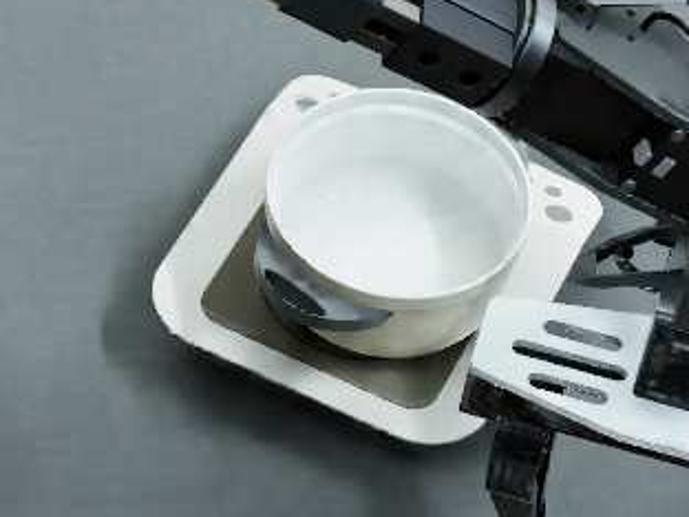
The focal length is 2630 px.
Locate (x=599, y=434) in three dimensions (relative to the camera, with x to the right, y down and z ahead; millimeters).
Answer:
(94, 65, 967)

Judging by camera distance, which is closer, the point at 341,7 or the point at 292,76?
the point at 341,7

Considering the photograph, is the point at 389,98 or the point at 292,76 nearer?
the point at 389,98

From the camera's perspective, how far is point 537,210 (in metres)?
1.20

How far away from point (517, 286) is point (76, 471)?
21.2 cm

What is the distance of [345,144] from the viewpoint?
116.5 centimetres

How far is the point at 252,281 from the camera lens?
3.776 ft

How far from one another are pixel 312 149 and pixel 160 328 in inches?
4.21

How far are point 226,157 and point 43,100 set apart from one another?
3.61 inches

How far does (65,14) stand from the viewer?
128.2cm

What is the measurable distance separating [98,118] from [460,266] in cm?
19.8

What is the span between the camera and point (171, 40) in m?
1.28

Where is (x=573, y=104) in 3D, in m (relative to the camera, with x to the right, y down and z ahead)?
(0.075, -0.050, 0.859)

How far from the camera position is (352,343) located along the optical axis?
3.666ft

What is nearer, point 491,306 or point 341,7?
point 341,7

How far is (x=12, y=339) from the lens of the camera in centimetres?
116.2

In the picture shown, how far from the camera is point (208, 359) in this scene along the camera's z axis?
1.15 meters

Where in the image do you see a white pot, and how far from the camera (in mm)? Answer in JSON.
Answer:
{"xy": [429, 222], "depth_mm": 1177}
